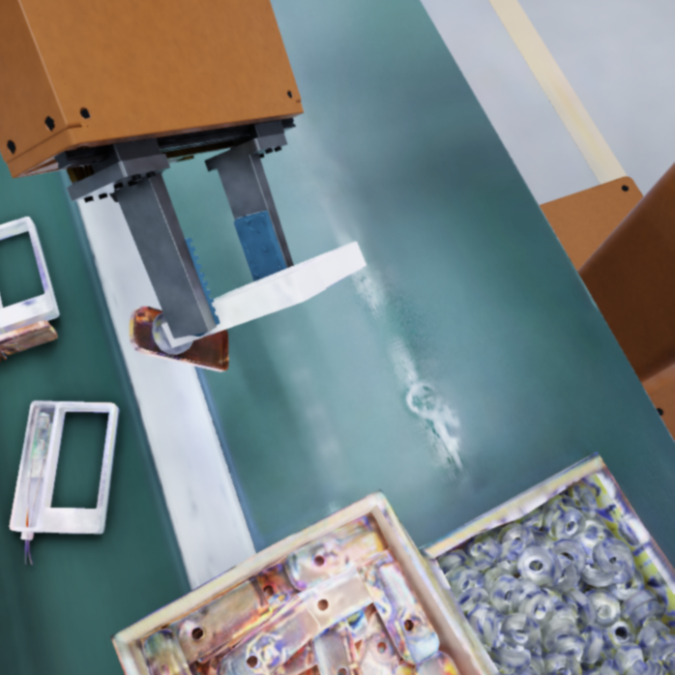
[INFO] the ring at 556,530 width across: 2cm.
[INFO] the ring at 556,530 depth (from camera): 41cm.
[INFO] camera depth of the metal strip at 253,605: 37cm.
